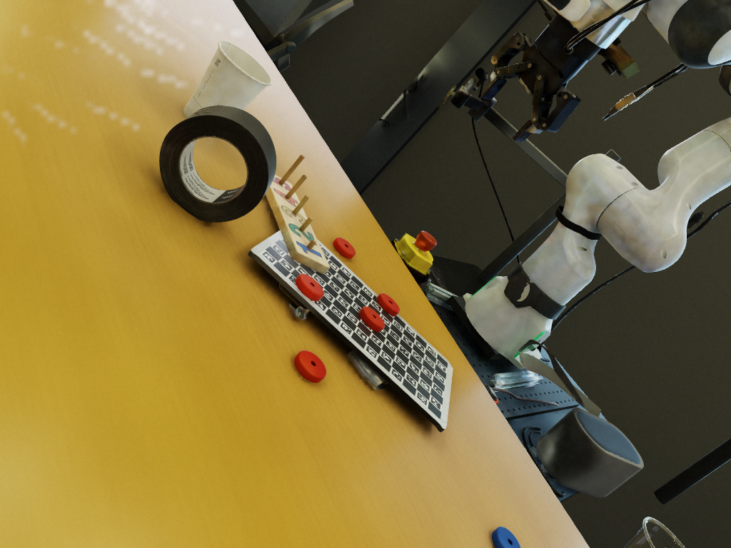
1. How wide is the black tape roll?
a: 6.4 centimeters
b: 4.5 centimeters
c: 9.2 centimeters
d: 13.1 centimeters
d: 13.1 centimeters
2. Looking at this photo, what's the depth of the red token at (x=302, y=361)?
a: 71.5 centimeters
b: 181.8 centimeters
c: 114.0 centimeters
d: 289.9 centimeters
a: 71.5 centimeters
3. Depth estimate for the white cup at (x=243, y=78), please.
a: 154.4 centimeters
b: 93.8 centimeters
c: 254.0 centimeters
b: 93.8 centimeters
